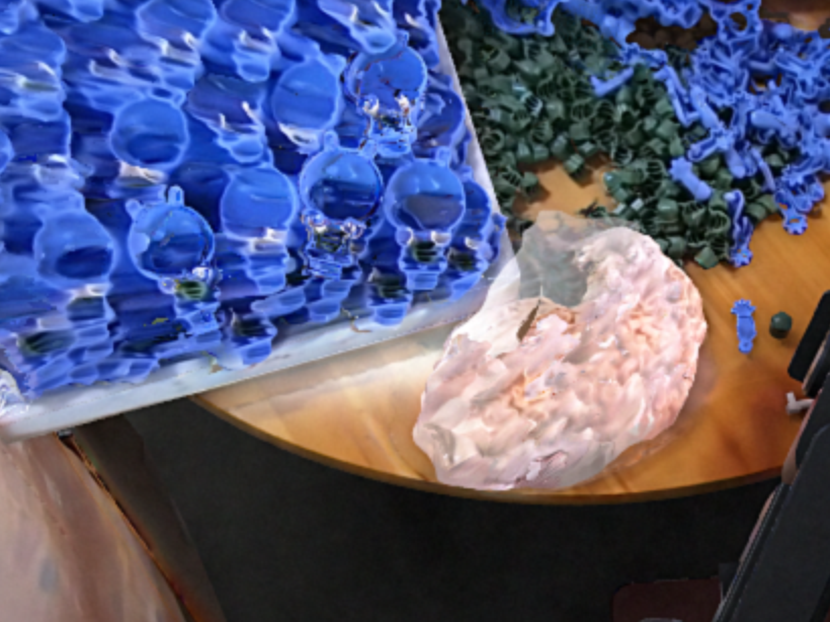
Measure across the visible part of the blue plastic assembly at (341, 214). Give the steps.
Physical size ~ 9.5 cm
Opposite edges: (341, 146), (341, 273)
Apparent size = 273 - 146 = 127 px
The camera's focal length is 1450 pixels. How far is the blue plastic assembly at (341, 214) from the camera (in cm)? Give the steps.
Distance = focal length * physical size / apparent size = 1450 * 9.5 / 127 = 108.5 cm
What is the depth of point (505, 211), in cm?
117.5
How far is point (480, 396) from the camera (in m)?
1.08
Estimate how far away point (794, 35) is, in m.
1.24
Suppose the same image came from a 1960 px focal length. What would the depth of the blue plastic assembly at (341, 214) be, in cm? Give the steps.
Distance = focal length * physical size / apparent size = 1960 * 9.5 / 127 = 146.6 cm
